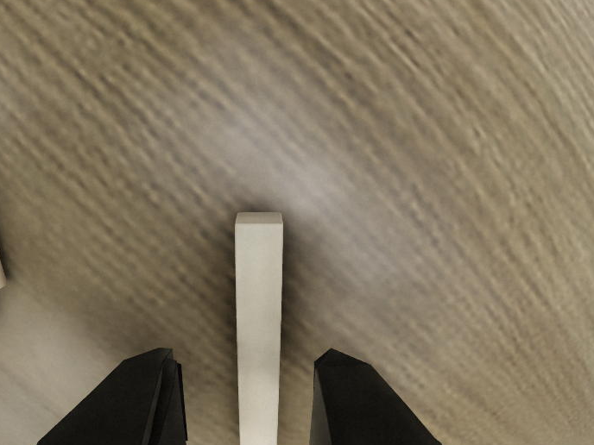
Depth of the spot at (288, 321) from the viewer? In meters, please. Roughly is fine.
Approximately 0.10 m.

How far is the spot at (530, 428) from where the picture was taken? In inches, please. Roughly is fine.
Approximately 5 in.

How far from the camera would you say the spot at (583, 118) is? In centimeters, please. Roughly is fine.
Approximately 9 cm.

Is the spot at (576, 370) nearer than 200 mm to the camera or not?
Yes.

